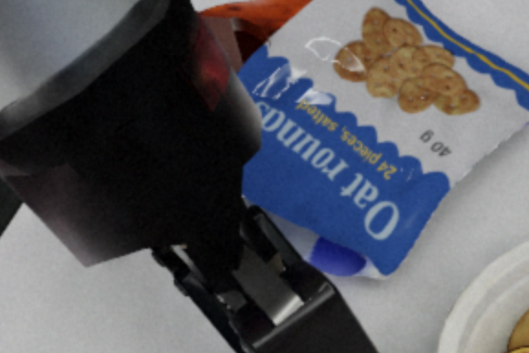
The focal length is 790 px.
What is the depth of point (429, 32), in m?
0.45
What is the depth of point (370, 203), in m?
0.40
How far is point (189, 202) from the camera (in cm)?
21.2
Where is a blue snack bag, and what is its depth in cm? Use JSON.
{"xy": [399, 128], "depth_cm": 41.9}
